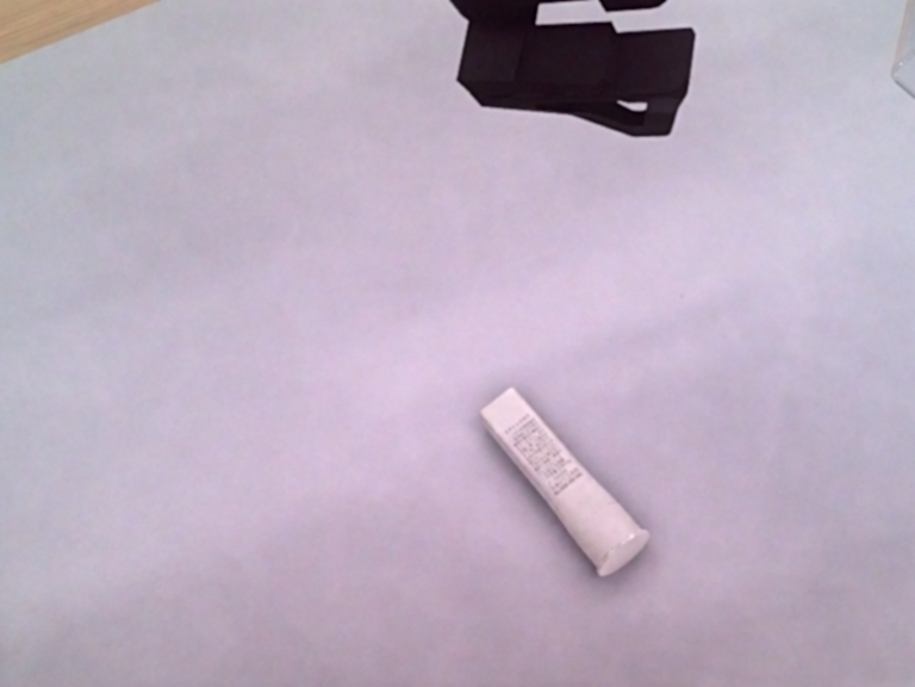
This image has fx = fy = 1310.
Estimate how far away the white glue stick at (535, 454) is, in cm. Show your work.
True span ≈ 2.1 cm
Edges: (519, 468), (556, 437)
Span in pixels = √((556 - 519)² + (468 - 437)²) = 48 px
Depth = focal length × true span / span in pixels = 1310 × 2.1 / 48 = 57.3 cm
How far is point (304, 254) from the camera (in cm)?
64.3
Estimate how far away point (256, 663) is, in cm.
56.6
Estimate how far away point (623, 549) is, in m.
0.539
